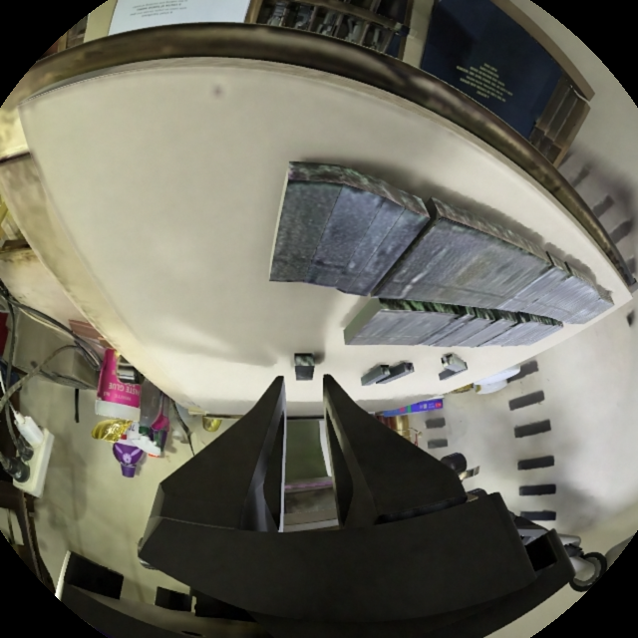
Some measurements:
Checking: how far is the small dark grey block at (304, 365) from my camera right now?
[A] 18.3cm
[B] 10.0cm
B
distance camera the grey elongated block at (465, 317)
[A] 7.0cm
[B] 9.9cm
A
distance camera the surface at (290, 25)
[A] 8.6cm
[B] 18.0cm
B
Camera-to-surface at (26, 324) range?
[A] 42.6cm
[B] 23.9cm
A
